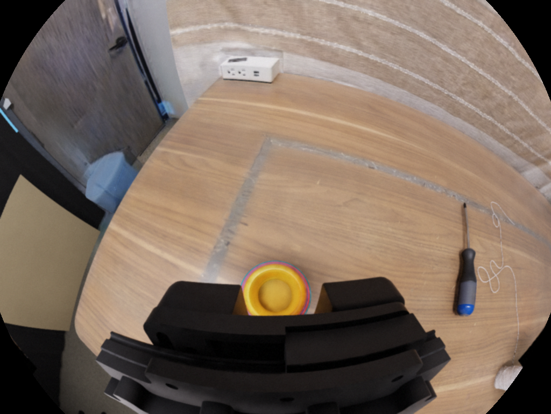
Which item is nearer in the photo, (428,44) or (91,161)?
(428,44)

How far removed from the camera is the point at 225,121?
1.223 feet

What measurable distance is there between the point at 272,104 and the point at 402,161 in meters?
0.289

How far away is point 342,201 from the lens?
0.289 metres

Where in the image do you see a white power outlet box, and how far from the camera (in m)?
(265,68), 0.402 m

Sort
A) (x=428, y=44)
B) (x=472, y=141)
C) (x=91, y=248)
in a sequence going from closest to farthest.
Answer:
(x=428, y=44) < (x=472, y=141) < (x=91, y=248)

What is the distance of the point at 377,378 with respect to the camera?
0.069 ft

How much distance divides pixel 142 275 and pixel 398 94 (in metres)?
0.667

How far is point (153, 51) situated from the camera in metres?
1.084

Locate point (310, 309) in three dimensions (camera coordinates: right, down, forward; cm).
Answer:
(4.2, 12.4, 22.3)

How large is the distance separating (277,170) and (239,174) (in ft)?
0.198

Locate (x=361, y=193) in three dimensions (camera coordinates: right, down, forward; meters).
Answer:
(0.134, -0.021, 0.296)

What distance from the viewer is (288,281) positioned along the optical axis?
0.665 ft

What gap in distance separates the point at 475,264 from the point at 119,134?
2.013m

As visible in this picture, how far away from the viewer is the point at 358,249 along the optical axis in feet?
0.840

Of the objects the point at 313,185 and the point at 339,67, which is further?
the point at 339,67

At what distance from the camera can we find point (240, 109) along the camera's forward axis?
390 millimetres

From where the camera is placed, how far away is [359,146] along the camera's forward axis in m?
0.341
